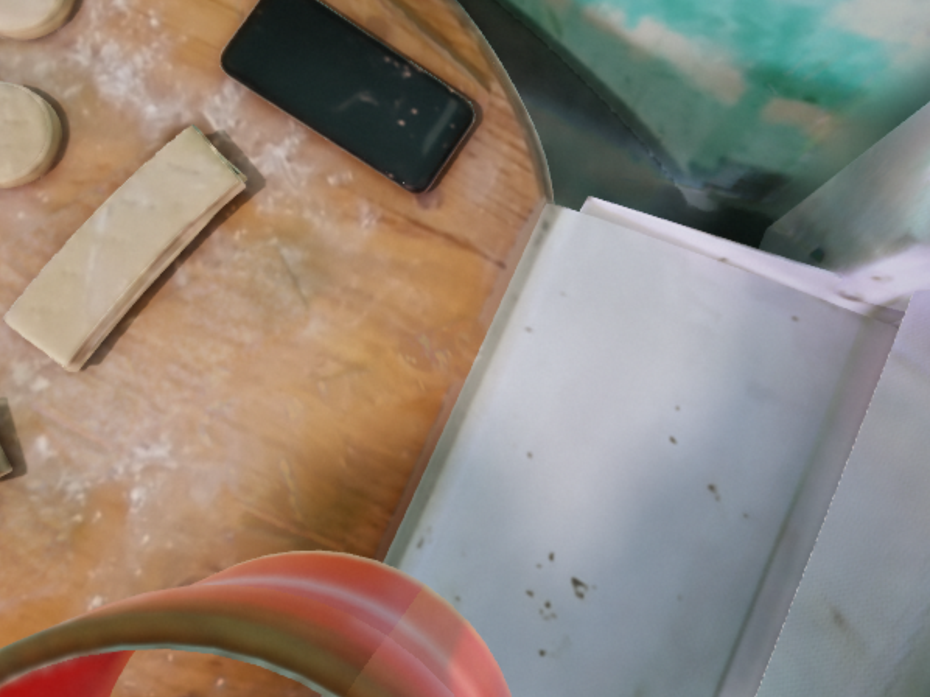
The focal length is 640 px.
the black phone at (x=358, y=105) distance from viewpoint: 16.5 in
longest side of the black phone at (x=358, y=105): 6.5 in
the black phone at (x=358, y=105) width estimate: 3.0 in
